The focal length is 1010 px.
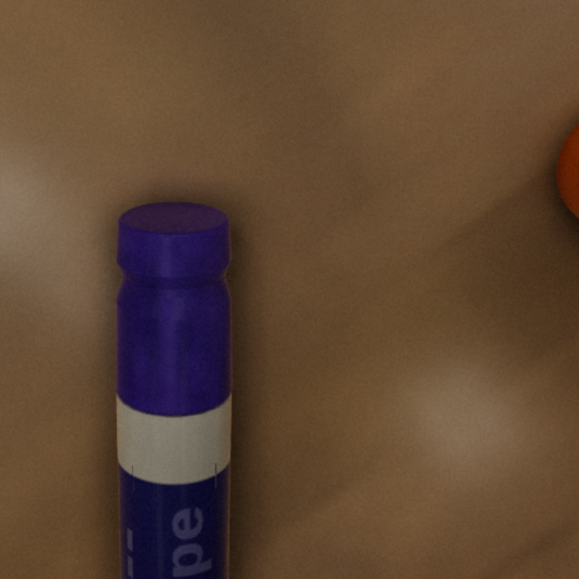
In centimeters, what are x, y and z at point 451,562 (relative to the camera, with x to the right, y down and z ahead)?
(2.7, 4.6, 17.7)

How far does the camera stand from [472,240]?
0.516 ft

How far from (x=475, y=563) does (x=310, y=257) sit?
0.06 meters

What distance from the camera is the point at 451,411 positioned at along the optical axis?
167mm

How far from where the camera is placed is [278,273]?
0.509 ft

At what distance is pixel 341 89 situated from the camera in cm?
14.7

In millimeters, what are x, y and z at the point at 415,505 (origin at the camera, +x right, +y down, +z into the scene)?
(20, 35, 172)

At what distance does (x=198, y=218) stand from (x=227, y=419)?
0.03 metres

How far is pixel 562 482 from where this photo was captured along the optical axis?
6.84 inches

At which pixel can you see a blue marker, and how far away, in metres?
(180, 450), 0.144 metres

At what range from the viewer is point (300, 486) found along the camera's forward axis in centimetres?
16.9

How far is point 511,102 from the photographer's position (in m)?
0.15

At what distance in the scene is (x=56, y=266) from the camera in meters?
0.15
